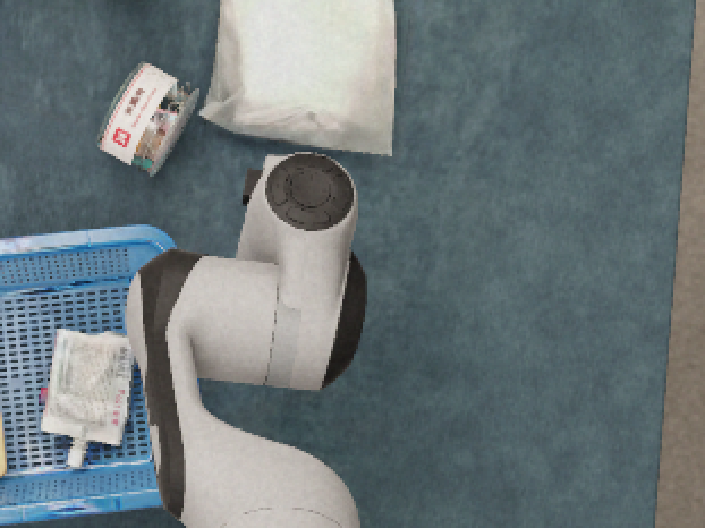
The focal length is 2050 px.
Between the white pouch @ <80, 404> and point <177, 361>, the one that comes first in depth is point <177, 361>.
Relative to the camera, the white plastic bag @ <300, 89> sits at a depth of 6.7 ft.
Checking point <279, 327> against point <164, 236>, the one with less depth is point <279, 327>.
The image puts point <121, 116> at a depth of 6.4 ft.
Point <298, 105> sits 6.7 ft from the camera.
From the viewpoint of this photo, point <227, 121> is 6.7 ft away.
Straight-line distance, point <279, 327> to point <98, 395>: 1.6 ft.
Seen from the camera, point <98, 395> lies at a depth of 6.6 ft.
